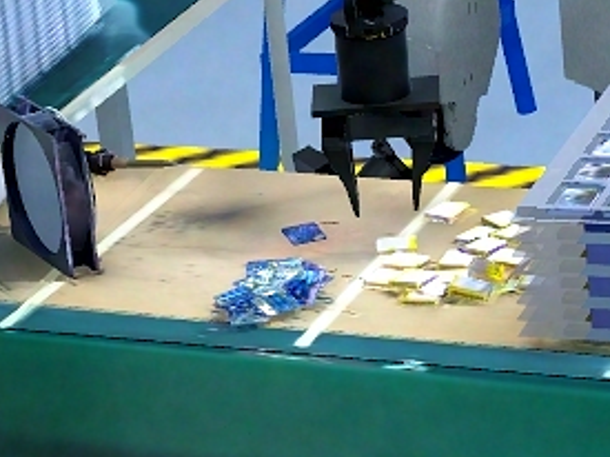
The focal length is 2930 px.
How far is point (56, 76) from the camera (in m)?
2.95
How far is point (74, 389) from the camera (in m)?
2.19
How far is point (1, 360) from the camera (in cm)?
225.0
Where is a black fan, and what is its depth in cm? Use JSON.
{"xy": [49, 200], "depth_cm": 240.8}
